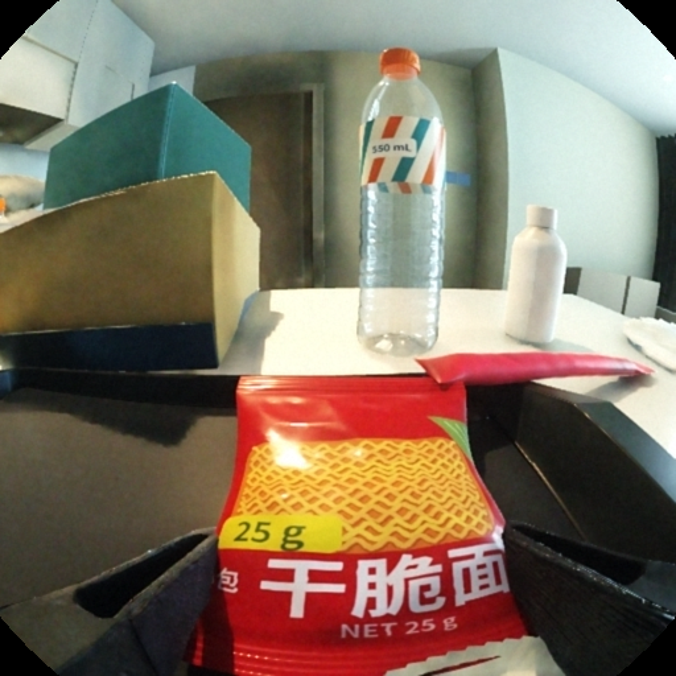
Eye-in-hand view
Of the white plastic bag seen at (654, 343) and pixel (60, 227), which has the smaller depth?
pixel (60, 227)
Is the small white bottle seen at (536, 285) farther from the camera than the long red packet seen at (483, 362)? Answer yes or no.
yes
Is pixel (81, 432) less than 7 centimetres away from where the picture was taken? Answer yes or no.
no
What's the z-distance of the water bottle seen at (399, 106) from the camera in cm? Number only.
15.6
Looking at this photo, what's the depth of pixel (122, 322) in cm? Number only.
18.9
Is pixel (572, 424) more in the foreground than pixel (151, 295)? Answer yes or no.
yes
